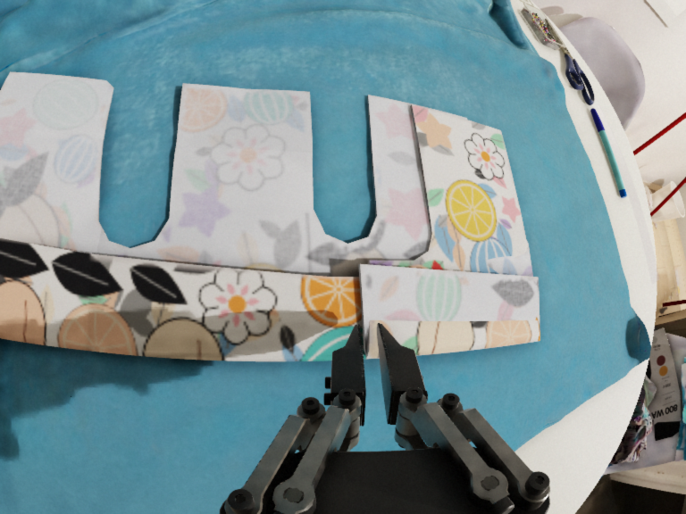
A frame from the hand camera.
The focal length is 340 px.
What's the 3D distance the turquoise pen @ [619, 179] to the surface at [154, 36] (centimeters)? -> Around 55.2 centimetres, point to point.
What is the distance between the camera and the navy handled scissors @ [570, 70] (centimeters)? -> Looks like 38.4 centimetres.
Are the camera and the surface at [235, 148] separated by more than 9 centimetres? True or false? -> true
Judging from the image, how far is the navy handled scissors @ [570, 70] from the surface at [235, 148] (centimeters)? -> Approximately 50.1 centimetres.
